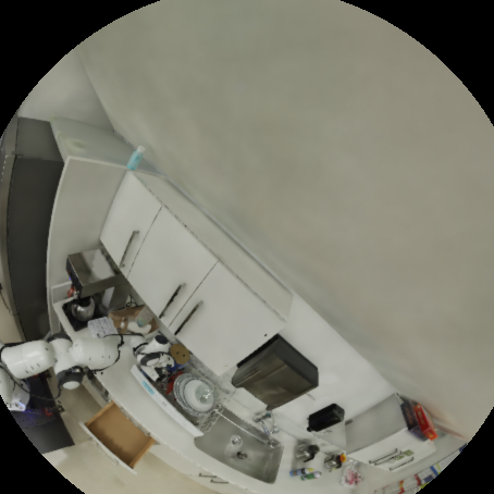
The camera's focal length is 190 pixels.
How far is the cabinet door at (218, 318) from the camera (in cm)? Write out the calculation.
Real size: about 34.0 cm
Edges: (192, 294), (253, 351)
Apparent size = sqrt((253 - 192)^2 + (351 - 294)^2) = 83 px
Distance = focal length * real size / apparent size = 190 * 34.0 / 83 = 77.8 cm
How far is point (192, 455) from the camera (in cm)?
70.3
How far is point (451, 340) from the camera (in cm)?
27.7
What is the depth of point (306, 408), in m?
1.11
